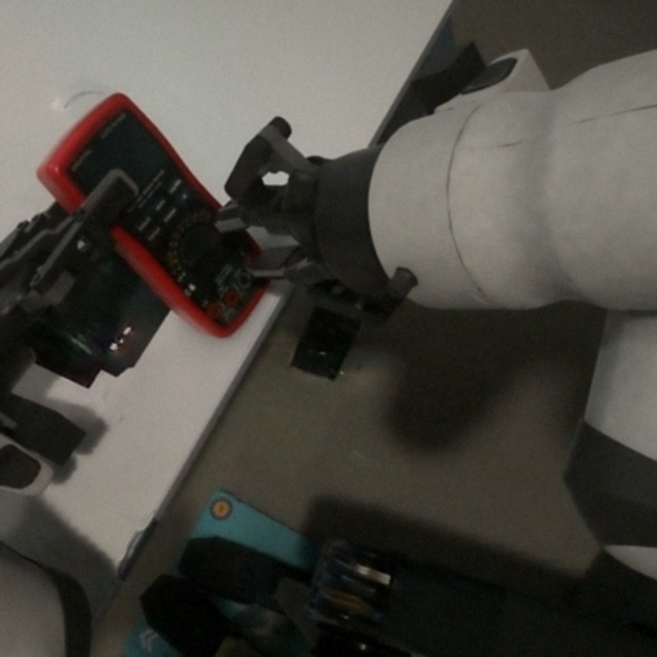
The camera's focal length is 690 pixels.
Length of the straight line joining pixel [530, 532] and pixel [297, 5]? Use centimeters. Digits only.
90.2
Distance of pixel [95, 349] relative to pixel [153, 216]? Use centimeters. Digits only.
12.8
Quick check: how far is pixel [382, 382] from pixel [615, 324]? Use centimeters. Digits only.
97.8
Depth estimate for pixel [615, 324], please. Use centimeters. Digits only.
29.0
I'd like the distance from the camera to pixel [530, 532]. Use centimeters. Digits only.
117.4
